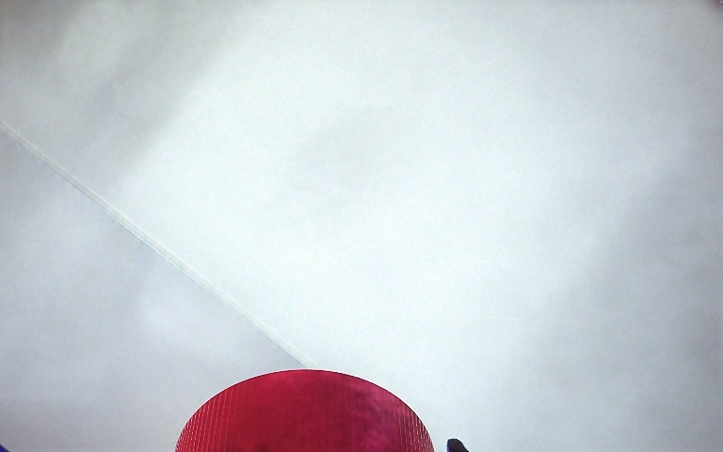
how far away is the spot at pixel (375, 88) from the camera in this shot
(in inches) 11.4
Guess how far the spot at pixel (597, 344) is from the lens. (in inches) 11.6
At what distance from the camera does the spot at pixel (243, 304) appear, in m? 0.298
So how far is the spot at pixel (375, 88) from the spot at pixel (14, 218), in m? 0.177
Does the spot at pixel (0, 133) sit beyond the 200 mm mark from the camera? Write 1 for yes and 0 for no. 1
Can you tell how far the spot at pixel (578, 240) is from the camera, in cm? 29.1
